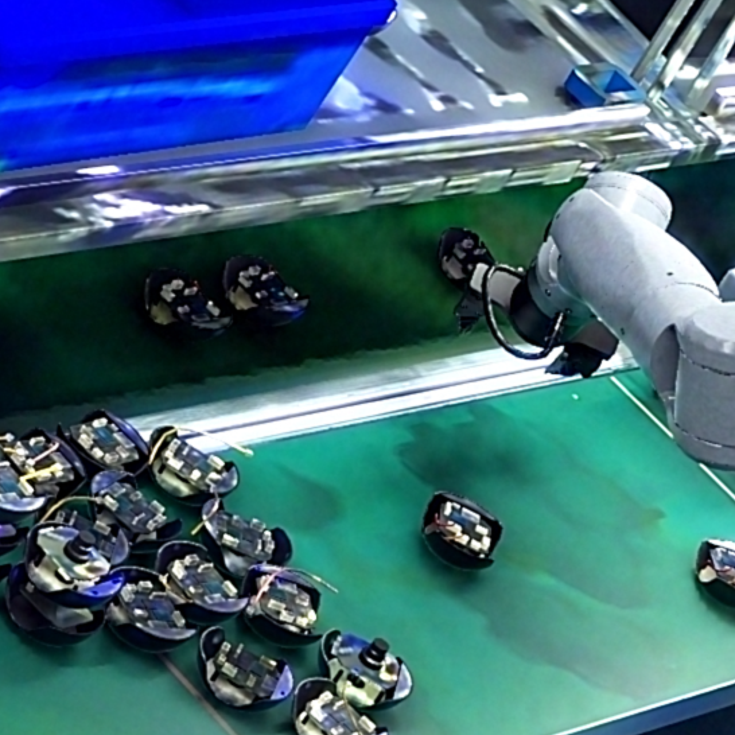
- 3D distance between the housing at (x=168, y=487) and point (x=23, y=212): 0.33 m.
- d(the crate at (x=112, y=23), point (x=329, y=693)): 0.63 m.
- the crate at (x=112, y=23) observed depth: 3.82 m.
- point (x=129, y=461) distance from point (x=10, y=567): 0.24 m.
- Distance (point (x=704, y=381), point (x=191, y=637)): 0.44 m.
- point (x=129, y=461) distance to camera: 3.68 m.
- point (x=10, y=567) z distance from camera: 3.46 m.
